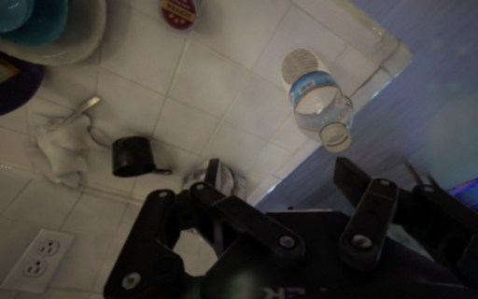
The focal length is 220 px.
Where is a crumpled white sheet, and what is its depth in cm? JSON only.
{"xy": [52, 151], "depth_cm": 44.8}
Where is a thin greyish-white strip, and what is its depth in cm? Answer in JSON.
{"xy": [63, 122], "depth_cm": 39.7}
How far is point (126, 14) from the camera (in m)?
0.30
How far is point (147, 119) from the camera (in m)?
0.42
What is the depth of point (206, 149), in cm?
48.1
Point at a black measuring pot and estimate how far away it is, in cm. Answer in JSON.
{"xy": [131, 162], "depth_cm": 38.8}
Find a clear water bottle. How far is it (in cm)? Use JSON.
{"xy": [309, 81], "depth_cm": 24.8}
